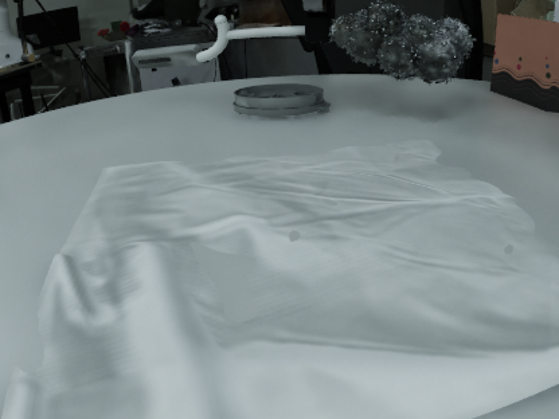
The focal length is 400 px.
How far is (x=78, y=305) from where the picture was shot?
0.111 m

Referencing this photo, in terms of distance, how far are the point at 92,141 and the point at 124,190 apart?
0.139 meters

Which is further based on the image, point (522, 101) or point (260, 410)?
point (522, 101)

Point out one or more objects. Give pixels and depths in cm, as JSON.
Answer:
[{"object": "orange tissue box", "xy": [538, 70], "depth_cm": 43.7}, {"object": "dark grey lid", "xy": [296, 100], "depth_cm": 33.0}, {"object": "white tissue sheet", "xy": [133, 308], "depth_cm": 11.2}]

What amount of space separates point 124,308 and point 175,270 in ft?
0.077

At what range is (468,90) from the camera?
1.707ft

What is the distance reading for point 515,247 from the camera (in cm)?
14.6

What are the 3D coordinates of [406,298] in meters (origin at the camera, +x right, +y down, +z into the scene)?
(0.039, 0.027, 0.119)

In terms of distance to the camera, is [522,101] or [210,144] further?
[522,101]

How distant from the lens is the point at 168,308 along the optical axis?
0.355ft

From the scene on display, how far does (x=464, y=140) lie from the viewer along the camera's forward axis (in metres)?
0.282

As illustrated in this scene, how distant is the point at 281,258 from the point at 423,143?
0.165 m

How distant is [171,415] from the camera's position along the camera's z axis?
0.076 meters

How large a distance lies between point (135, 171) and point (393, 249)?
0.156 meters

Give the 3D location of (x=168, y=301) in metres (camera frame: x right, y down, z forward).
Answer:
(-0.032, 0.026, 0.111)

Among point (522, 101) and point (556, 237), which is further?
point (522, 101)

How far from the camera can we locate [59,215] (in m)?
0.187

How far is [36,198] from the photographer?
0.697ft
